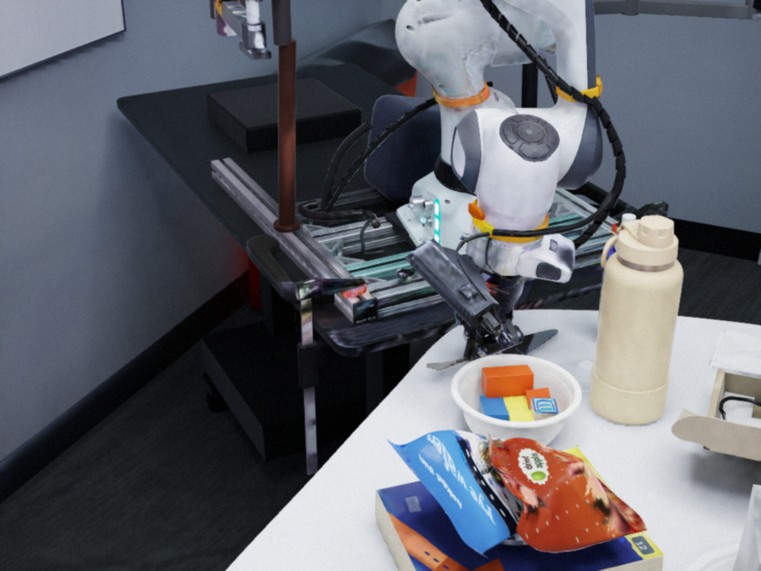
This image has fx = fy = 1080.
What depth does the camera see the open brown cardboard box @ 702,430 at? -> 113.4 centimeters.
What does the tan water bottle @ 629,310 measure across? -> 8.9 centimeters.
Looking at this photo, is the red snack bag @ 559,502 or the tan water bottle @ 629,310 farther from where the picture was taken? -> The tan water bottle.
